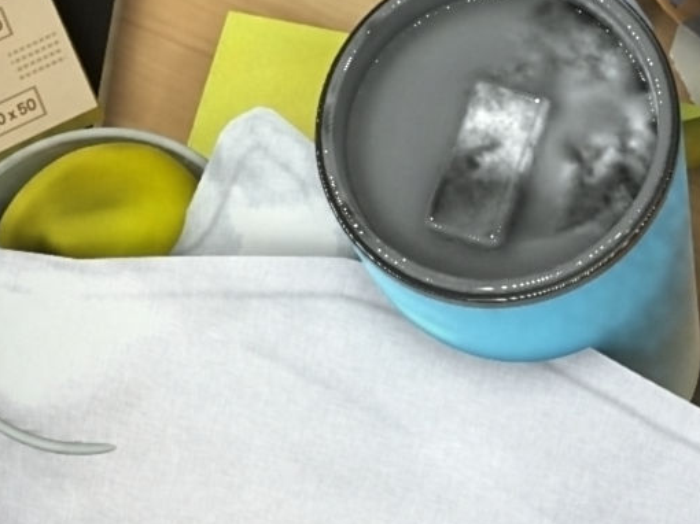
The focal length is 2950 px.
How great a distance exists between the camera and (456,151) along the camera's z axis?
2.294 ft

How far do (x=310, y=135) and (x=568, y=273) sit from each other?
194mm

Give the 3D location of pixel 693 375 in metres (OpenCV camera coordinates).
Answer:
(0.097, 0.032, 0.834)

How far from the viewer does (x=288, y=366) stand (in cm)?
73.6

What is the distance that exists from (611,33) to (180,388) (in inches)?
5.53

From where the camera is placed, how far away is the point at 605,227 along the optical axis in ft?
2.272

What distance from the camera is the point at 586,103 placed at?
27.69 inches

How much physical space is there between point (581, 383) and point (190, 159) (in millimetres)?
123

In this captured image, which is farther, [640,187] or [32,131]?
[32,131]

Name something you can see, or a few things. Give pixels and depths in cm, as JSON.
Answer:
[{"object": "small tan block", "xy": [6, 87], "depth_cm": 89.9}, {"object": "light blue tumbler", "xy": [559, 157], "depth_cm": 70.0}]

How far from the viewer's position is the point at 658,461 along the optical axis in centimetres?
72.2

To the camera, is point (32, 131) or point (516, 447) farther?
point (32, 131)

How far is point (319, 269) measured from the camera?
734 millimetres

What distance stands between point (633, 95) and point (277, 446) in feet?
0.414

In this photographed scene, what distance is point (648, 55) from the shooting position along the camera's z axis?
693 mm

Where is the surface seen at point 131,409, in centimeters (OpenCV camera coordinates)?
(-5.5, 3.7, 74.7)

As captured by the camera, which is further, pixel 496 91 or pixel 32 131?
pixel 32 131

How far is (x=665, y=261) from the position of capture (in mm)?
719
